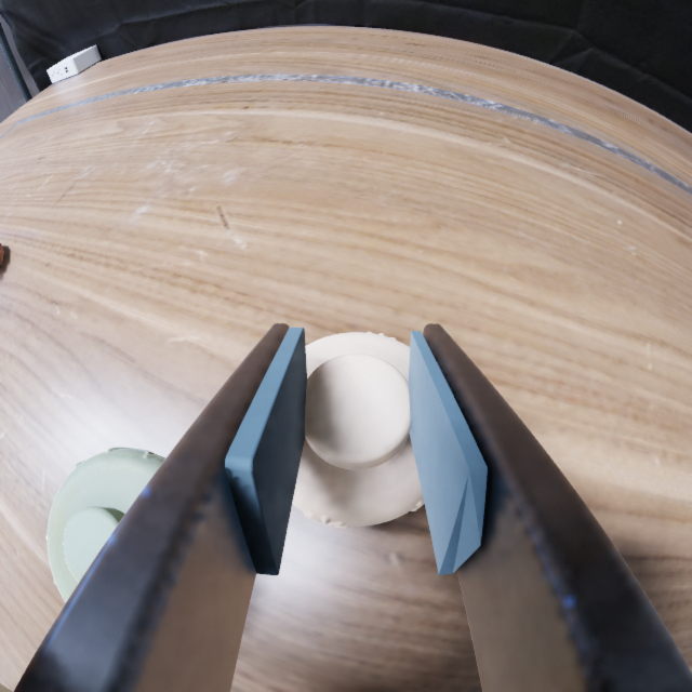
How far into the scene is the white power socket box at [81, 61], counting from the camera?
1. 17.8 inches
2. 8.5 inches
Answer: 1.
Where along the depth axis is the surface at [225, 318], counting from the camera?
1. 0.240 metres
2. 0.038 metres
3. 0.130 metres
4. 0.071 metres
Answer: 3.
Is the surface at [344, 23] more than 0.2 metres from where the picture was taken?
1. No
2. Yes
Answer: 2.
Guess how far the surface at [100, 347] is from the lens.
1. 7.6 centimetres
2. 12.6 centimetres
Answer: 2.
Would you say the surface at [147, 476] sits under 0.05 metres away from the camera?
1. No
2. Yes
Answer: 1.
